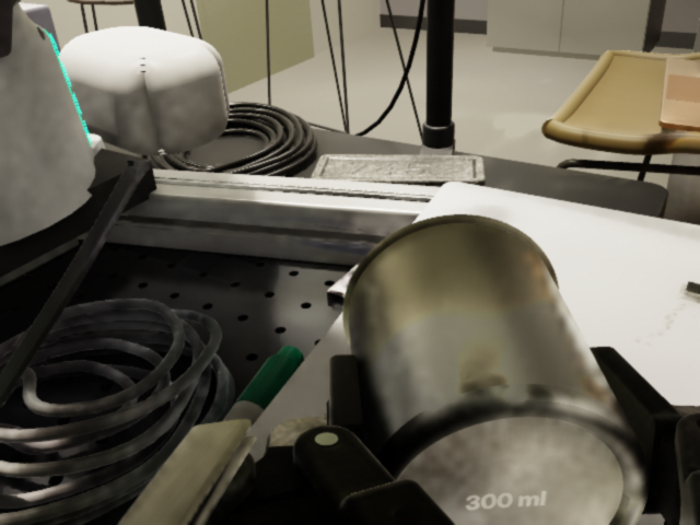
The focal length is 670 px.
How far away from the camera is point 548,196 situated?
0.50 meters

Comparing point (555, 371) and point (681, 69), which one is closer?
point (555, 371)

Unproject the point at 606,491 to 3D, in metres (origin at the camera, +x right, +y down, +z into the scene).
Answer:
(0.051, 0.045, 0.132)

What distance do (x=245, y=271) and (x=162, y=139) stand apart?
0.622 feet

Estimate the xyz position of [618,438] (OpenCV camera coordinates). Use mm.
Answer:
(49, 32, 122)

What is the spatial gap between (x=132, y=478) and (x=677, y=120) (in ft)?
2.67

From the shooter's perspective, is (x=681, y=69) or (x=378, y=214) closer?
(x=378, y=214)

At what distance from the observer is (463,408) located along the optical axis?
0.12 meters

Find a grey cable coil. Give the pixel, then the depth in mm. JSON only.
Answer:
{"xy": [42, 445], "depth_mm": 275}

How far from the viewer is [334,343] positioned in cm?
27.1

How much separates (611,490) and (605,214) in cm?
25.6

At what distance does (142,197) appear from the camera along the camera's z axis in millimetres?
417

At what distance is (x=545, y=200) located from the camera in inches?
14.83

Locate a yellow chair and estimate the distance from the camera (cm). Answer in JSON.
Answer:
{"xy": [627, 78], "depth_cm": 107.6}

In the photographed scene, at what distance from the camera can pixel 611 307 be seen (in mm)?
290

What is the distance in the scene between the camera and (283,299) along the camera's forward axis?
15.13 inches

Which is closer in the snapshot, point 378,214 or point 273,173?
point 378,214

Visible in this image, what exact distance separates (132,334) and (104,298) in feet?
0.21

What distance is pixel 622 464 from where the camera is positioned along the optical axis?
127mm
